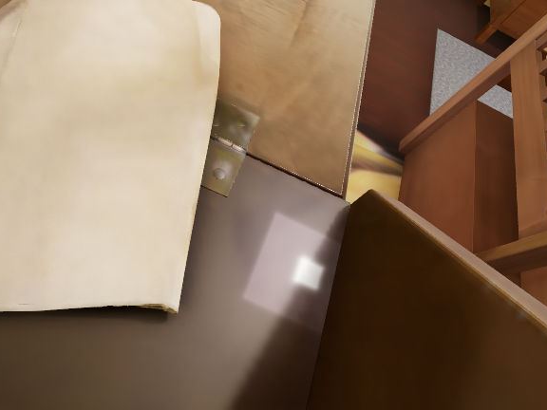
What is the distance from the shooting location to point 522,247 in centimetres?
59.0

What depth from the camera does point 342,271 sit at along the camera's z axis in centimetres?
15.7

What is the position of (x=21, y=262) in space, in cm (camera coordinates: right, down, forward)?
(-9.2, 2.1, 11.6)

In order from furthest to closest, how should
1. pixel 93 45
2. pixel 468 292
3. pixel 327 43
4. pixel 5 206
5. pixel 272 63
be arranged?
1. pixel 327 43
2. pixel 272 63
3. pixel 93 45
4. pixel 5 206
5. pixel 468 292

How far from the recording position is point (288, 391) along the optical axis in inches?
5.24

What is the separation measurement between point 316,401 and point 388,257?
0.06 meters

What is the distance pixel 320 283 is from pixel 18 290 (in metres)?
0.12

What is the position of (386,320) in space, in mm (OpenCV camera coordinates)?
(36, 37, 110)

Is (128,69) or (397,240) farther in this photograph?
(128,69)

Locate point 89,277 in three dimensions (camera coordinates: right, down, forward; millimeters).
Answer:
(-67, 26, 117)

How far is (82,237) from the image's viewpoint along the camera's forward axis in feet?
0.40

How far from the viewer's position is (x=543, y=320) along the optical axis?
0.07m

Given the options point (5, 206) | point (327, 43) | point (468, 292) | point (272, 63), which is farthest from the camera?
point (327, 43)

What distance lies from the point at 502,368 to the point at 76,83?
18.3cm

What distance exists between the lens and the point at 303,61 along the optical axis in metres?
0.24

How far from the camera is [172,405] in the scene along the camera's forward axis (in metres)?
0.12

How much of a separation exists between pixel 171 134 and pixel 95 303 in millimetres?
77

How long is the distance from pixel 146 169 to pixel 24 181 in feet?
0.16

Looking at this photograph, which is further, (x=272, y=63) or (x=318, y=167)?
(x=272, y=63)

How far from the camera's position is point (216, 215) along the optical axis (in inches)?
6.07

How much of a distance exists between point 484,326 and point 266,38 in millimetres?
224

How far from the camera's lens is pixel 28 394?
4.16 inches

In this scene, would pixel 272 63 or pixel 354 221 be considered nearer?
pixel 354 221
